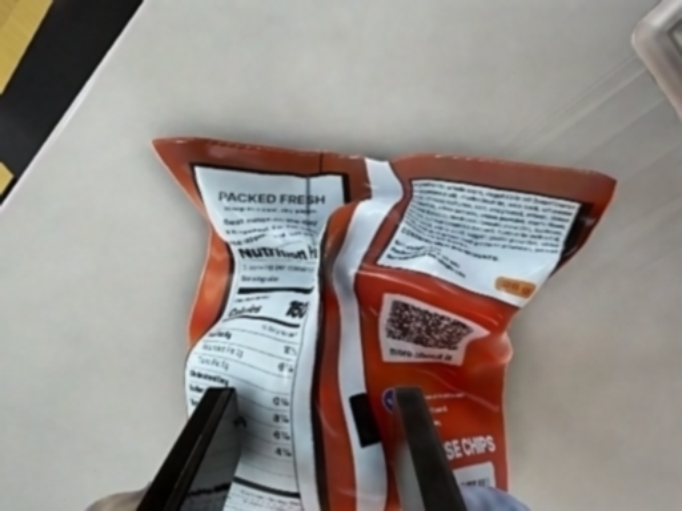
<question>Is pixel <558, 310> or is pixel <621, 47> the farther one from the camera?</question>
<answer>pixel <558, 310></answer>
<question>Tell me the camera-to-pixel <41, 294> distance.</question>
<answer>around 12.5 cm</answer>
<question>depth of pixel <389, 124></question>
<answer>around 10.9 cm</answer>
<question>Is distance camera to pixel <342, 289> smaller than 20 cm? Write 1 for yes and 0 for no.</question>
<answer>1</answer>
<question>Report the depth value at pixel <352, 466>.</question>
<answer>around 8.1 cm</answer>
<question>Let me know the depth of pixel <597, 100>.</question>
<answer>around 10.7 cm</answer>
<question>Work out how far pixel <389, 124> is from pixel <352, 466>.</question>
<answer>around 10.2 cm</answer>
